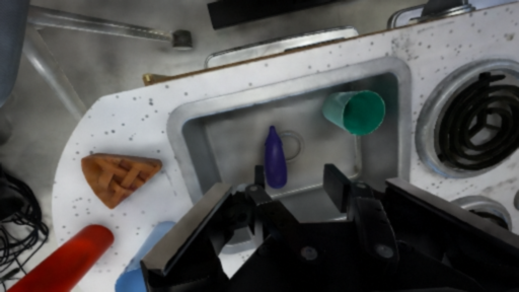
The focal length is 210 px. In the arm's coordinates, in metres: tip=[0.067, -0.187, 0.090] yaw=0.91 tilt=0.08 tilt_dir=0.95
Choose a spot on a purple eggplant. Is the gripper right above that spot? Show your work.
Purple eggplant: pixel (274, 161)
Going straight down, the gripper lands at: (272, 138)
Offset right in the picture ≈ 0.000 m
Offset up in the picture ≈ -0.029 m
Picture right, in the arm's axes = (cos(yaw), sin(yaw)) = (cos(0.91), sin(0.91)) = (0.614, 0.790)
Picture up, in the arm's axes = (-sin(yaw), cos(yaw)) = (-0.790, 0.614)
Move = offset right × picture right + offset up × picture up = 0.000 × (0.614, 0.790) + (-0.029) × (-0.790, 0.614) = (0.023, -0.018) m
New position = tip + move = (0.067, -0.187) + (0.023, -0.018) = (0.090, -0.205) m
Length of the move = √(0.023² + (-0.018)²) = 0.029 m
Lined up (within 0.02 m)? 0.029 ≥ 0.02, so no
